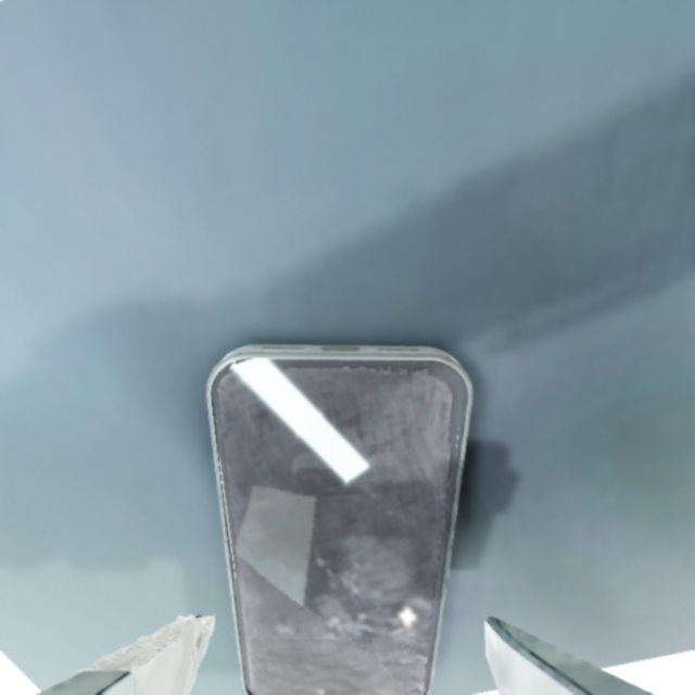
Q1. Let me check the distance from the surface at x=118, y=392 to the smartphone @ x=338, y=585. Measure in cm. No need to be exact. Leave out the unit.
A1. 10

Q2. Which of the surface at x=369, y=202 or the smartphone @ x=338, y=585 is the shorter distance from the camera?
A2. surface at x=369, y=202

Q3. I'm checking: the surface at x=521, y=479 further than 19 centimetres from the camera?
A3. no

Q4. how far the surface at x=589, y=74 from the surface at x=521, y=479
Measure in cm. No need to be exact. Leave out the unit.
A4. 12

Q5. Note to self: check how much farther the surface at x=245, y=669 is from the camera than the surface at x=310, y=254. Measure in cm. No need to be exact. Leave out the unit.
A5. 4

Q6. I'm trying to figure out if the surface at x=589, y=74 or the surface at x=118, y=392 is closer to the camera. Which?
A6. surface at x=589, y=74

